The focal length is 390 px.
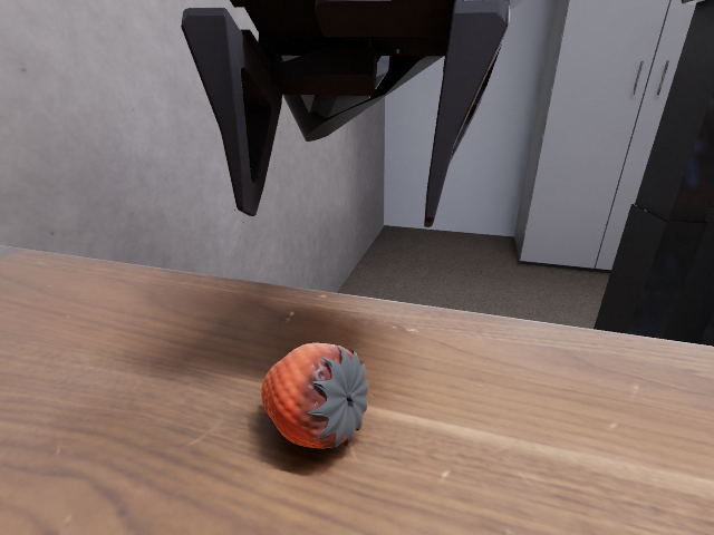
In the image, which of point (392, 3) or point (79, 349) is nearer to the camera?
point (392, 3)

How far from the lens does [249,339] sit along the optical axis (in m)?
0.252

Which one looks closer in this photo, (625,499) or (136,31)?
(625,499)

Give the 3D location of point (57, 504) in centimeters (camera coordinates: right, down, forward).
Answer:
(-11.8, 9.3, 15.4)

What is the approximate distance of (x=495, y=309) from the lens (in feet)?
6.312

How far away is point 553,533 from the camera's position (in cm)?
14.3

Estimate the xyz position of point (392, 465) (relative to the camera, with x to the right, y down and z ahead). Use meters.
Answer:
(0.015, 0.085, 0.169)

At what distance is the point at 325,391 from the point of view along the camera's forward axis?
6.14 inches

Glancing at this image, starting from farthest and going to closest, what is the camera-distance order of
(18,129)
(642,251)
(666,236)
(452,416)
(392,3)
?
(18,129), (642,251), (666,236), (452,416), (392,3)

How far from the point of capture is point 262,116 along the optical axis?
0.199 metres

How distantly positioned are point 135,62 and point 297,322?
2.468 ft

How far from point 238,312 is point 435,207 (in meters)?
0.179

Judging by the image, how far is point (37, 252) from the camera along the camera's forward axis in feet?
1.258

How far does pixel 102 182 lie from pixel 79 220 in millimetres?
82

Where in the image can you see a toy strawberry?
(334, 381)

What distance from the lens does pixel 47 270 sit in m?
0.347

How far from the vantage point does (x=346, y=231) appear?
212.9 centimetres

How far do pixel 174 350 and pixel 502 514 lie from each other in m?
0.197
